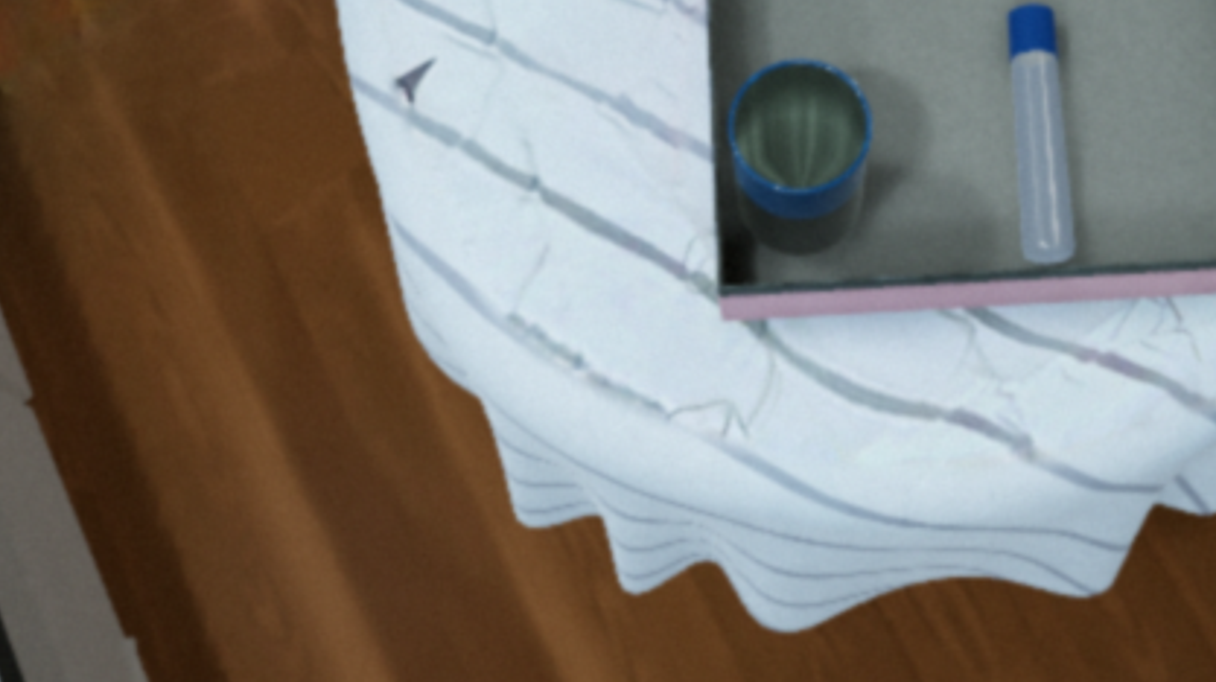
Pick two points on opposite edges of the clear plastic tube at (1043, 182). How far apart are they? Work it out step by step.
Real size ~ 11.3 cm
Edge pixels: (1036, 53), (1048, 261)
Apparent size = sqrt((1048 - 1036)**2 + (261 - 53)**2) = 208 px
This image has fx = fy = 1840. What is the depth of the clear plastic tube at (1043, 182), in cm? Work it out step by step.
Distance = focal length * real size / apparent size = 1840 * 11.3 / 208 = 100.0 cm
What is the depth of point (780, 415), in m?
0.937
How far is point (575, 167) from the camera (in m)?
0.987
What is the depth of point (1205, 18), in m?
1.005
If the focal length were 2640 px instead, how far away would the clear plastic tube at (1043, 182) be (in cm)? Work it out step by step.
Distance = focal length * real size / apparent size = 2640 * 11.3 / 208 = 143.4 cm
